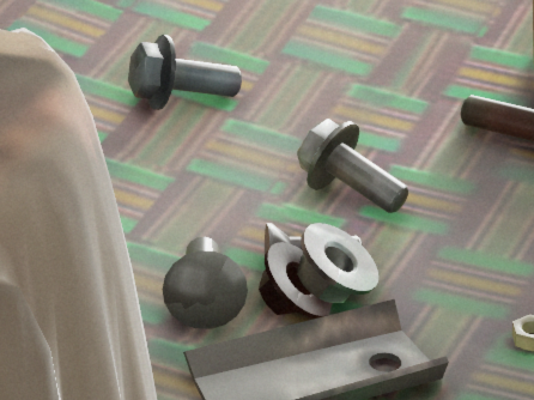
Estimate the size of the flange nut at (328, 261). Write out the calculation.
True size ~ 2.5 cm
Edge pixels: (301, 234), (361, 294)
Apparent size = sqrt((361 - 301)**2 + (294 - 234)**2) = 85 px
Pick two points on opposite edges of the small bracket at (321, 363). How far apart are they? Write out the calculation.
True size ~ 6.6 cm
Edge pixels: (199, 394), (411, 341)
Apparent size = sqrt((411 - 199)**2 + (394 - 341)**2) = 219 px
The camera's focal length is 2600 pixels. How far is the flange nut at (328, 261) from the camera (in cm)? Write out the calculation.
Depth = focal length * true size / apparent size = 2600 * 2.5 / 85 = 76.5 cm
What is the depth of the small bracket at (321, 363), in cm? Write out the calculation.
Depth = focal length * true size / apparent size = 2600 * 6.6 / 219 = 78.4 cm
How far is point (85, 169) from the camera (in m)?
0.519
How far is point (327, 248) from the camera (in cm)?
77.7
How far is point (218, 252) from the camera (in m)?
0.782
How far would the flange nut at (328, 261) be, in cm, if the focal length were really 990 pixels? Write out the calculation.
Depth = focal length * true size / apparent size = 990 * 2.5 / 85 = 29.1 cm
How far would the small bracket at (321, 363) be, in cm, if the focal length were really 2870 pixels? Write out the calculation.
Depth = focal length * true size / apparent size = 2870 * 6.6 / 219 = 86.5 cm
